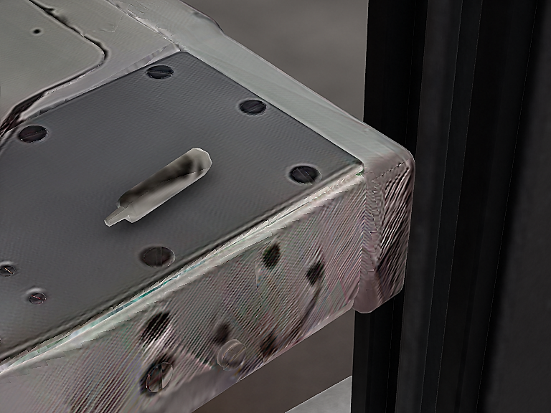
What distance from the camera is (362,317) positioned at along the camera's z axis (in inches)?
25.02

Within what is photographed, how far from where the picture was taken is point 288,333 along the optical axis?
34.8 cm

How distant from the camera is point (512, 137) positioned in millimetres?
489

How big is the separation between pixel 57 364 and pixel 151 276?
1.33 inches

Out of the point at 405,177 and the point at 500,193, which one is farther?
the point at 500,193

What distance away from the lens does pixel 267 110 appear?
0.357 m

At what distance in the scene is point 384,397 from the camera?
679 millimetres

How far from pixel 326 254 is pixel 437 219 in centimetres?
21.9

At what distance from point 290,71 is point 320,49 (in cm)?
7.5

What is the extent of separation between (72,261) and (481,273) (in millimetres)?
274

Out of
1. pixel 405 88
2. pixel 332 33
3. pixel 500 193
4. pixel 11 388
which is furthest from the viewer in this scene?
pixel 332 33

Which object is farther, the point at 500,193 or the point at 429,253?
the point at 429,253

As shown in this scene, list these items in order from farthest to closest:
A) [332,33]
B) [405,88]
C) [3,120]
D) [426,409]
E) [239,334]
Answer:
[332,33]
[426,409]
[405,88]
[3,120]
[239,334]

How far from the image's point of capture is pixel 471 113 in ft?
1.596

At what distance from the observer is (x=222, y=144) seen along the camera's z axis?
34.3 centimetres

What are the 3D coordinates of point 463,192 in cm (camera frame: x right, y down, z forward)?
(8.2, -0.6, 51.3)

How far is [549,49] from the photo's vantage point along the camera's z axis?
0.457 meters

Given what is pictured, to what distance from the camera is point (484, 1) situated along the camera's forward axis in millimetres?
452

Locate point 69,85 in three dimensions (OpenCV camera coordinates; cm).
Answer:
(-6.4, -3.8, 36.5)

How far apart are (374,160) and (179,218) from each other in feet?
0.205

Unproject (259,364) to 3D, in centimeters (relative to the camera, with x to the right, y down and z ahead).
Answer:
(-0.5, 4.6, 34.5)

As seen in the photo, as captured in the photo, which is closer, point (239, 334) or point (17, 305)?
point (17, 305)

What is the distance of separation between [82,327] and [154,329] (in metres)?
0.023
